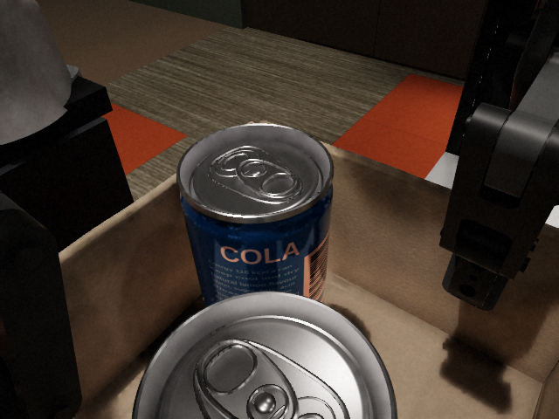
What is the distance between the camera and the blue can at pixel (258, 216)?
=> 12.4 centimeters
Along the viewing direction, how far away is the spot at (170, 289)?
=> 24.0 centimeters
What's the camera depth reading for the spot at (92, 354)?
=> 20.7 centimeters
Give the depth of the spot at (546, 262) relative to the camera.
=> 18.0 centimeters
